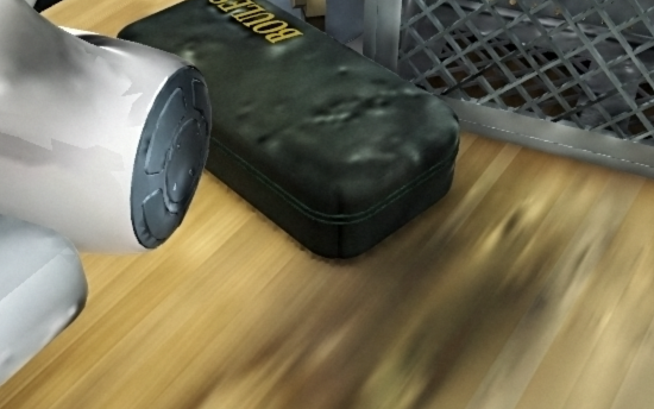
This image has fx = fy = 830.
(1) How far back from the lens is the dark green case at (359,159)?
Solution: Approx. 61.8 centimeters
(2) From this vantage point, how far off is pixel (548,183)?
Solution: Approx. 71.4 centimeters
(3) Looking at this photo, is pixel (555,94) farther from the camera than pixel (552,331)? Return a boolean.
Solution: True
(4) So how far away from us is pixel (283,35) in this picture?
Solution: Approx. 74.3 centimeters
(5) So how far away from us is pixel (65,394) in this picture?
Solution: Approx. 56.0 centimeters
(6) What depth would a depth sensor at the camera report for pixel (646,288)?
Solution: Approx. 62.7 centimeters
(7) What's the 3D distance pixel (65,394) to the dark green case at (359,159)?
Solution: Approx. 26.3 centimeters
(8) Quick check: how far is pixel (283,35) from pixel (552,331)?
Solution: Approx. 34.9 centimeters
